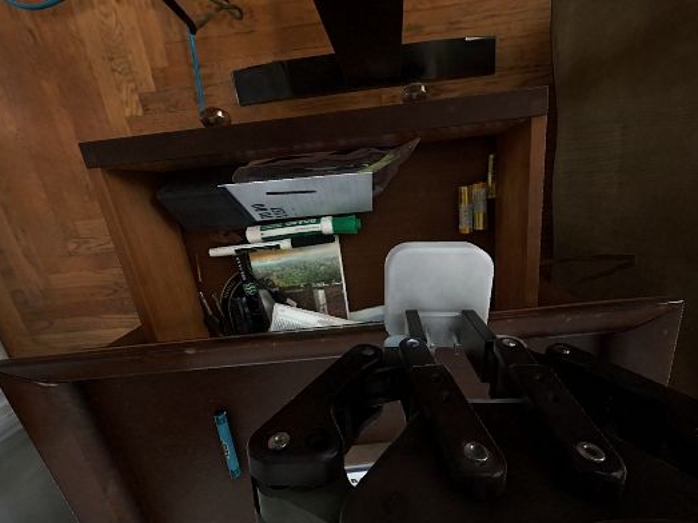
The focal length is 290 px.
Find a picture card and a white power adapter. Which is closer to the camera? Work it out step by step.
Picture card: pixel (323, 268), depth ≈ 33.1 cm
White power adapter: pixel (426, 286), depth ≈ 16.1 cm
Depths: 16.1 < 33.1
Closer: white power adapter
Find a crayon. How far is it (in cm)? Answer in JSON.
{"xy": [227, 446], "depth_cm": 26.5}
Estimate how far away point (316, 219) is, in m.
0.31
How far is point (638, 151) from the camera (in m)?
0.51
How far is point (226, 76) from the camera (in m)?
0.77
